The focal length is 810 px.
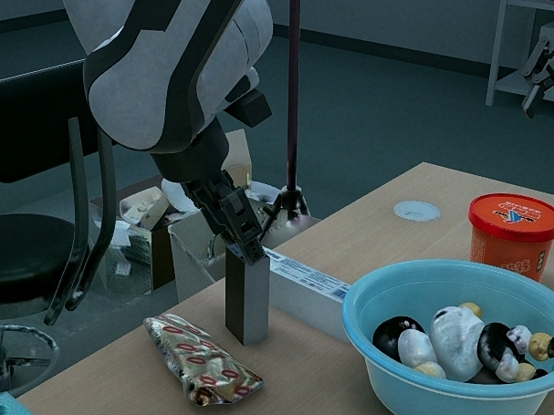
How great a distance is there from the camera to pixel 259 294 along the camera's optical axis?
0.894 metres

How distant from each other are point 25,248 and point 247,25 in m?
0.928

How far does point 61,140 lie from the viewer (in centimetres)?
114.0

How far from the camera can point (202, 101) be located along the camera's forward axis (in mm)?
606

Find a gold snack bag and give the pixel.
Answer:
(225, 379)

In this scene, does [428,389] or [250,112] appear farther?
[250,112]

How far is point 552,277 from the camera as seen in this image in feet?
3.538

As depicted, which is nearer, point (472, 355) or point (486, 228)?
point (472, 355)

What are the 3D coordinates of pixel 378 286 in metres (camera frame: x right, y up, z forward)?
(0.111, -0.087, 0.887)

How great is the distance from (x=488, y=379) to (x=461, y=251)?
37.0cm

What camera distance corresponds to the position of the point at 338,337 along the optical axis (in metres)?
0.930

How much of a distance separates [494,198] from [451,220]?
0.190 metres

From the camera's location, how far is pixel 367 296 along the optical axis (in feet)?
2.859

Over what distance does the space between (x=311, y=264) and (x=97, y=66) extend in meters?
0.561

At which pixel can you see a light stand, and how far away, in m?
(296, 198), 2.146 m

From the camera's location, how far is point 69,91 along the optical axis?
44.41 inches

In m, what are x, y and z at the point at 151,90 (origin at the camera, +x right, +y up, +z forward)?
(-0.090, 0.083, 0.575)

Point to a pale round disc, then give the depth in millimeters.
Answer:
[402,209], 1255 millimeters

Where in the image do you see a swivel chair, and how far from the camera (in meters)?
(15, 261), 1.397 meters

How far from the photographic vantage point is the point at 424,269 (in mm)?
915

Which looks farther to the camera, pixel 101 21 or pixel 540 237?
pixel 540 237
